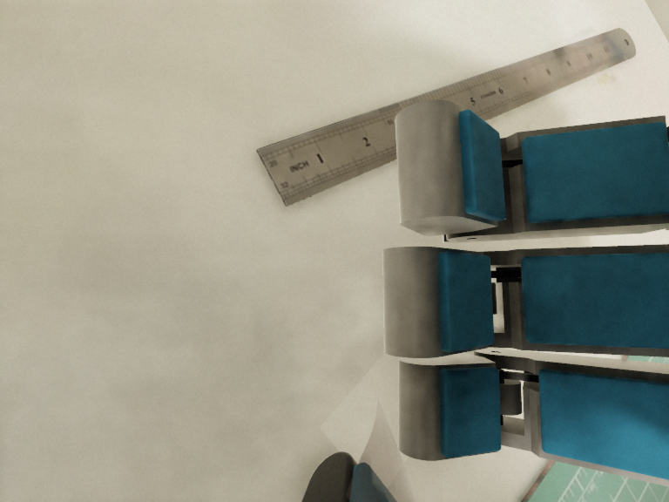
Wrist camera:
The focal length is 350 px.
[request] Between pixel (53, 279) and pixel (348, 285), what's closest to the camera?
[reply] pixel (53, 279)
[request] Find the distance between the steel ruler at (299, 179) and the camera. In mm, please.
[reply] 145
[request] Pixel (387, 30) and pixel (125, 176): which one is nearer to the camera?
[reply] pixel (125, 176)
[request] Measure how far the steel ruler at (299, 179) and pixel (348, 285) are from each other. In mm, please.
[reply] 48
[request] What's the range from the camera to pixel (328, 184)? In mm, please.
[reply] 149
